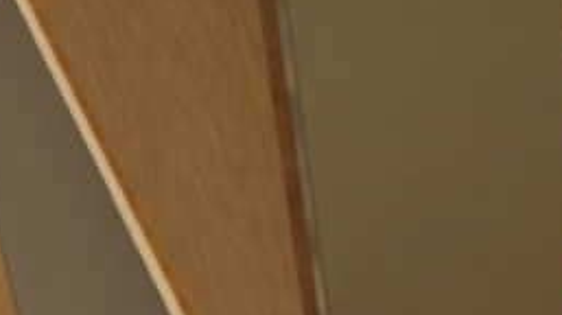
The camera depth at the spot at pixel [217, 278] is 68.1 cm.
Along the camera's viewing axis, the spot at pixel [125, 60] is 69.7 cm out.
From the lens, the spot at pixel [195, 75] is about 62.5 cm away.
Measured from the camera, the spot at pixel [68, 287] sits behind the spot at pixel [173, 241] by 21.2 cm.
Measured from the camera, the spot at pixel [200, 154] is 65.0 cm away.
